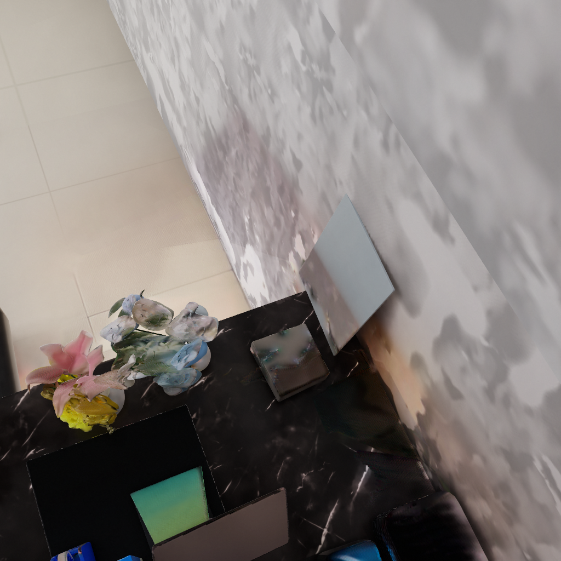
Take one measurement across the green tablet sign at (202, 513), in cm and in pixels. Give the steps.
Physical span: about 26.9 cm
Opposite edges: (137, 513), (287, 513)
Span in the image = 287 - 137 = 150 px
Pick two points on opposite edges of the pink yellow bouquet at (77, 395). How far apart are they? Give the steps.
Physical span: about 18.1 cm
Opposite edges: (53, 343), (92, 426)
Span in the image = sqrt((92 - 53)^2 + (426 - 343)^2) = 92 px
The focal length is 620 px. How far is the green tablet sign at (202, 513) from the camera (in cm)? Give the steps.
Depth = focal length * physical span / span in the image = 620 * 26.9 / 150 = 111.2 cm
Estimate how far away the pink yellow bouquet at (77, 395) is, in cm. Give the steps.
Depth = focal length * physical span / span in the image = 620 * 18.1 / 92 = 122.0 cm
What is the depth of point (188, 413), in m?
1.268
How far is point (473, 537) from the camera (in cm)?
121.9
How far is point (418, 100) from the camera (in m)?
0.929
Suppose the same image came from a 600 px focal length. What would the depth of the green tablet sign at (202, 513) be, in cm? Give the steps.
Depth = focal length * physical span / span in the image = 600 * 26.9 / 150 = 107.6 cm
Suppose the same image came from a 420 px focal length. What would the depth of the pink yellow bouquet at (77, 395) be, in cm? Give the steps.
Depth = focal length * physical span / span in the image = 420 * 18.1 / 92 = 82.6 cm
